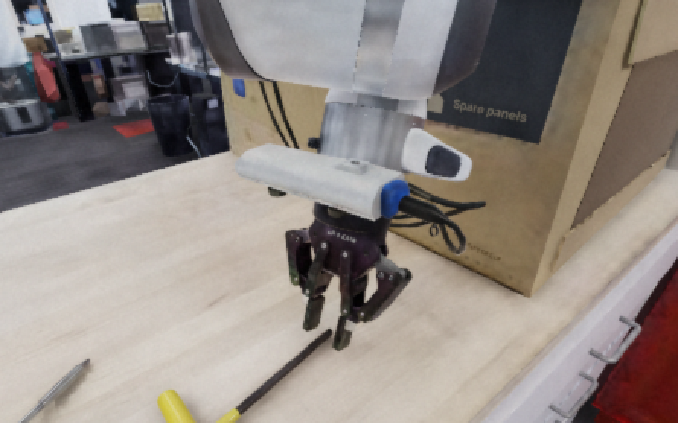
please estimate depth for the yellow wrench at pixel x=172, y=402
A: 100 mm
B: 174 mm
C: 303 mm
D: 58 mm
C
Can you tell if the spot at pixel x=404, y=5 is more than 270 mm away from the camera?
A: No
B: Yes
A
the spot at pixel x=445, y=373 vs the spot at pixel x=194, y=251, which is further away
A: the spot at pixel x=194, y=251
B: the spot at pixel x=445, y=373
A
what depth is the spot at pixel x=244, y=9 at
A: 117 mm
B: 208 mm
B
Can you tell how far the spot at pixel x=607, y=8 is from the camera?
A: 355 mm
B: 207 mm
A
What's the camera's distance to the spot at pixel x=477, y=84?
A: 1161 mm
B: 446 mm
C: 1875 mm
D: 719 mm
B
how about the spot at pixel x=43, y=341, is it farther than 300 mm from the camera
A: No
B: Yes
B
how far is it the yellow wrench at pixel x=172, y=402 to the spot at pixel x=43, y=341
A: 213 mm
B: 99 mm
C: 22 mm
D: 46 mm
A
